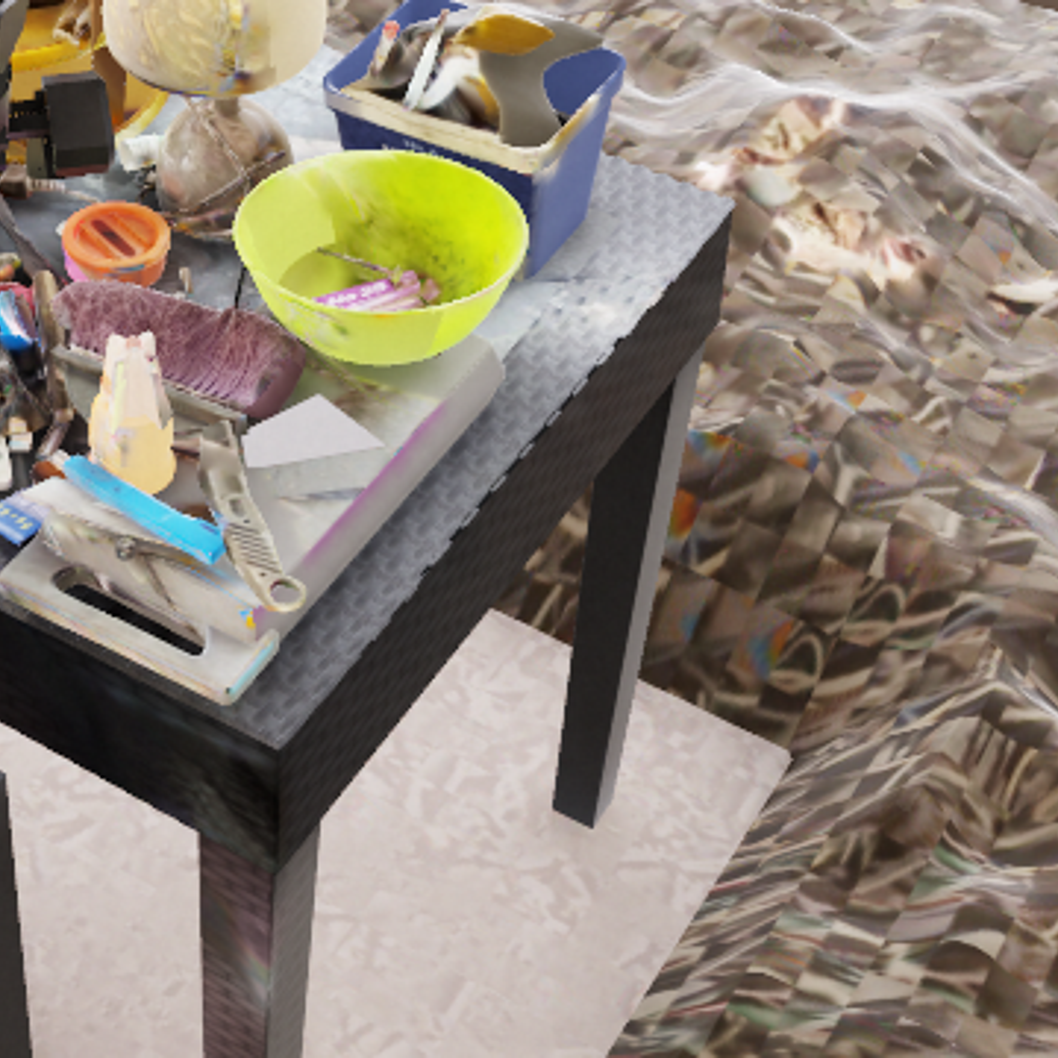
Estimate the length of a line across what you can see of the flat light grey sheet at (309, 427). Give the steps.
Actual size ≈ 7.0 cm
Edge pixels: (241, 440), (354, 420)
Size in pixels = √((354 − 241)² + (440 − 420)²) = 115 px
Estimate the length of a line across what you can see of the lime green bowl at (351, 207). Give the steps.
Actual size ≈ 17.3 cm
Edge pixels: (240, 257), (522, 257)
Size in pixels = 522 − 240 = 282 px
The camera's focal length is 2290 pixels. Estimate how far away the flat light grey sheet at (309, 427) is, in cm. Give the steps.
Distance = focal length × actual size ÷ size in pixels = 2290 × 7.0 ÷ 115 = 139.4 cm
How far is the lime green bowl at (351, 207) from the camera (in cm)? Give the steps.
Distance = focal length × actual size ÷ size in pixels = 2290 × 17.3 ÷ 282 = 140.5 cm
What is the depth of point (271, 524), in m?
1.327
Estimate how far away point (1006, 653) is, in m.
2.078
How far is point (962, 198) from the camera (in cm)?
240.7
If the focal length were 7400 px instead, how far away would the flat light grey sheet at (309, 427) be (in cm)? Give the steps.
Distance = focal length × actual size ÷ size in pixels = 7400 × 7.0 ÷ 115 = 450.4 cm
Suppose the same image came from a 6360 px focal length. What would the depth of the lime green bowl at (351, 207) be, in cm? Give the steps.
Distance = focal length × actual size ÷ size in pixels = 6360 × 17.3 ÷ 282 = 390.2 cm
